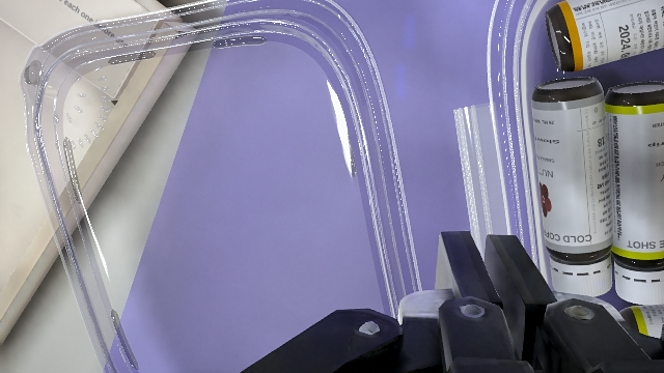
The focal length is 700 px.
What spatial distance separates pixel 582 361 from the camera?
0.109 meters

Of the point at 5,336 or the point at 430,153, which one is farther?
the point at 5,336

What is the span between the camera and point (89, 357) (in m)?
0.328

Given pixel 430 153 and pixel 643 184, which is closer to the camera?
pixel 643 184

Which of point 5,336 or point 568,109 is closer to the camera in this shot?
point 568,109

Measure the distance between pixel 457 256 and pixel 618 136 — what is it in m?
0.117

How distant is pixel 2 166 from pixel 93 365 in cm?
10.1

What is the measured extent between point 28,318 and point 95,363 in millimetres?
38

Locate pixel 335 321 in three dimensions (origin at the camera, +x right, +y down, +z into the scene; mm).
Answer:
(1, 23, 119)

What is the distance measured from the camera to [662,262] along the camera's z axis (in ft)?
0.805

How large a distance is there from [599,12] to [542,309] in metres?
0.132

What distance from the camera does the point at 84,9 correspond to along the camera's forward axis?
25.0cm

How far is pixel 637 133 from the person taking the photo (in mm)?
234

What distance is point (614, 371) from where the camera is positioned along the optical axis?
0.323 feet

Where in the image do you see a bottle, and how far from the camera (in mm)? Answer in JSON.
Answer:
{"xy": [563, 134], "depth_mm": 237}

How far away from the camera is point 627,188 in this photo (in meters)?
0.242

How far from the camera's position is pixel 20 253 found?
1.033ft

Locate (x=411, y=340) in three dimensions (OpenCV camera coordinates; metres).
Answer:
(0.014, 0.027, 0.124)
